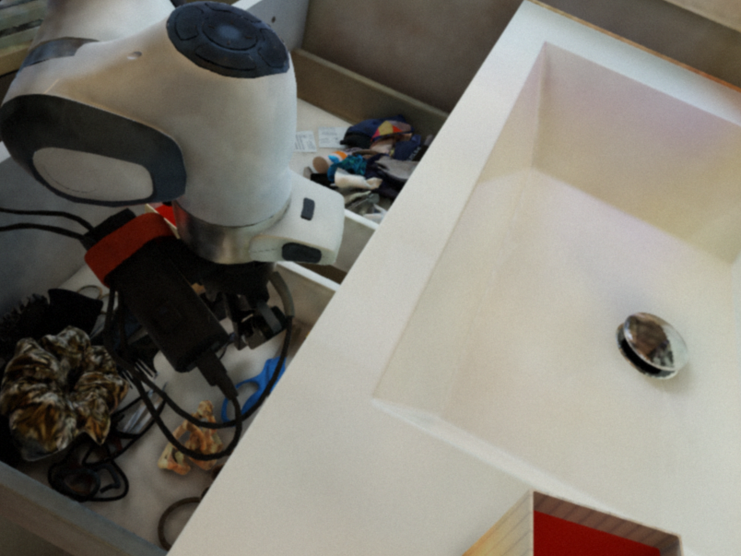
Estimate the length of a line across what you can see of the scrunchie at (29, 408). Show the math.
Physical size ≈ 9.1 cm
Edges: (46, 335), (75, 437)
Apparent size = √((75 − 46)² + (437 − 335)²) = 106 px
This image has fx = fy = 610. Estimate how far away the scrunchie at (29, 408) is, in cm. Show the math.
Distance from the camera = focal length × physical size ÷ apparent size = 610 × 9.1 ÷ 106 = 52.4 cm
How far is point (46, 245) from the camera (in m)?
0.586
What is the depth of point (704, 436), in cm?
54.6
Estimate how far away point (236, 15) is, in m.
0.368
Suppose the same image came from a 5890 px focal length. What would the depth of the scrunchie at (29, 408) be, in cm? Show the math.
Distance from the camera = focal length × physical size ÷ apparent size = 5890 × 9.1 ÷ 106 = 505.7 cm
